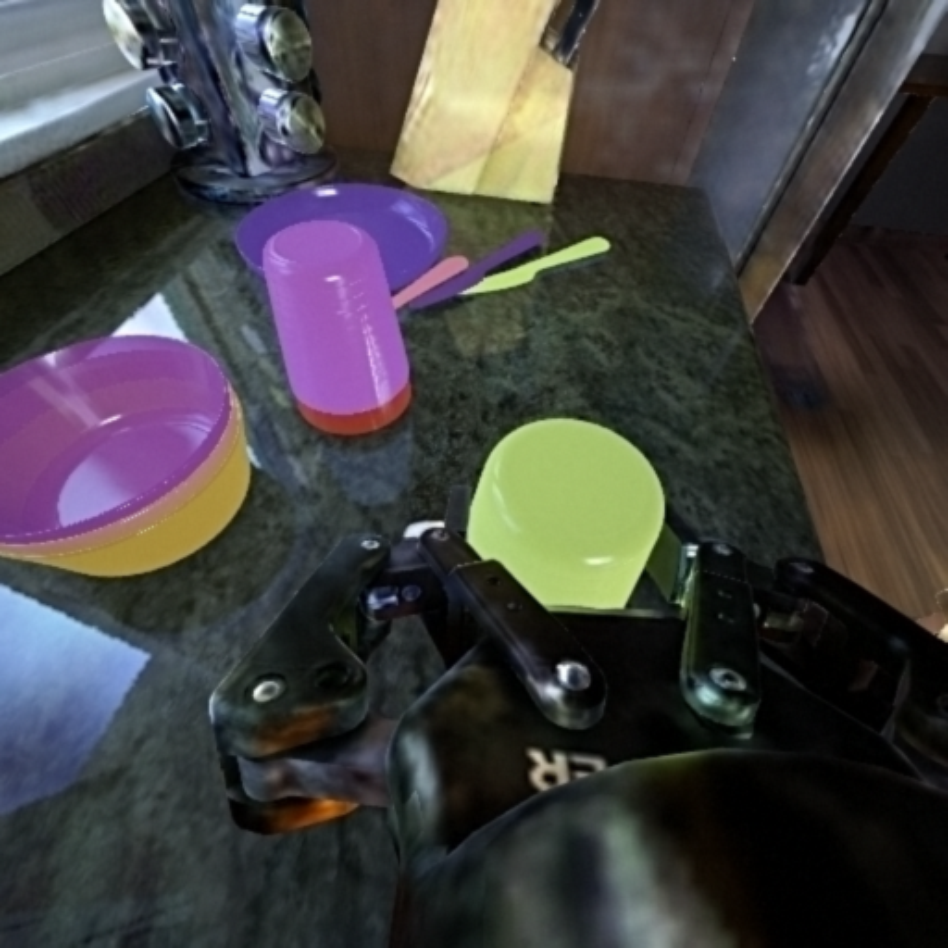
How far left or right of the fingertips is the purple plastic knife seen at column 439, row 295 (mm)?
left 62
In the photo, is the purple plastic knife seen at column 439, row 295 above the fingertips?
yes
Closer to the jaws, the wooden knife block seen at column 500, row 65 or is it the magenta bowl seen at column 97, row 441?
magenta bowl
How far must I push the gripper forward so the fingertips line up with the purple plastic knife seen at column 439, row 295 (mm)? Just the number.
235
